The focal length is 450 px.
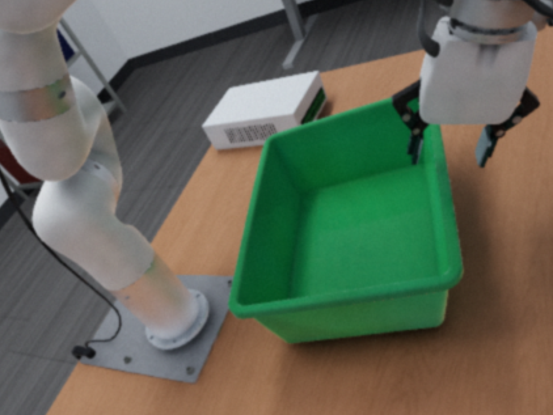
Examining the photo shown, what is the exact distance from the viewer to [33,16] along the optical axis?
391 mm

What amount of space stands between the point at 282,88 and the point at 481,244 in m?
0.635

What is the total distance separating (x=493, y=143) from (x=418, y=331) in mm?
257

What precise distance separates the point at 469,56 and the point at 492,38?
2.6cm

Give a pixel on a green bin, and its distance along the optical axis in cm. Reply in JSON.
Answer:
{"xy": [341, 181], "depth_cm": 89.5}

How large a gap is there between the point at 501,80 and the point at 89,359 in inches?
30.68

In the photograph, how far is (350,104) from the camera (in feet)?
3.670

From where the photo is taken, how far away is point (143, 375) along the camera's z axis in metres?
0.725

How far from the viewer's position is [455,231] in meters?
0.537

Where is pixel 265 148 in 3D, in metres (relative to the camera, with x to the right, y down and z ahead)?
(-0.022, -0.087, 0.850)

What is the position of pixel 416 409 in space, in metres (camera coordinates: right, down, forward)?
(0.173, 0.256, 0.516)

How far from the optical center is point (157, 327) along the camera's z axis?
0.716m

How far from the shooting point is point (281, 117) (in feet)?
3.449

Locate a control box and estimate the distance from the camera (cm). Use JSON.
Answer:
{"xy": [296, 93], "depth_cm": 109.0}

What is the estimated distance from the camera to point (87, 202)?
1.918 feet

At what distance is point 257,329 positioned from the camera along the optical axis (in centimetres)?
71.1
